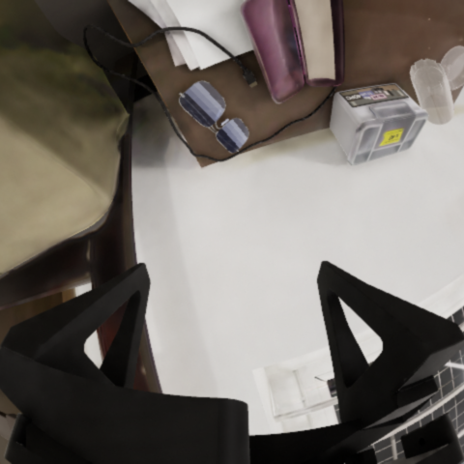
[request] Along the gripper's pointing direction, would the blue tinted glasses at [212, 107] lie beyond a 35 cm advance? Return a boolean.
[reply] False
[request] How far must the fingertips go to be at the white paper at [187, 56]?
[reply] The white paper at [187, 56] is 21.5 cm away.
[request] what in-plane offset gets the end effector aligned with the clear cylindrical cup at [440, 111] in the wrist cam view
[reply] 34.7 cm to the right and 11.8 cm up to line up with the clear cylindrical cup at [440, 111].
[request] Okay so which is closer to the fingers, the black charging cable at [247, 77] or the plastic box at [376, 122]?
[reply] The black charging cable sits closer.
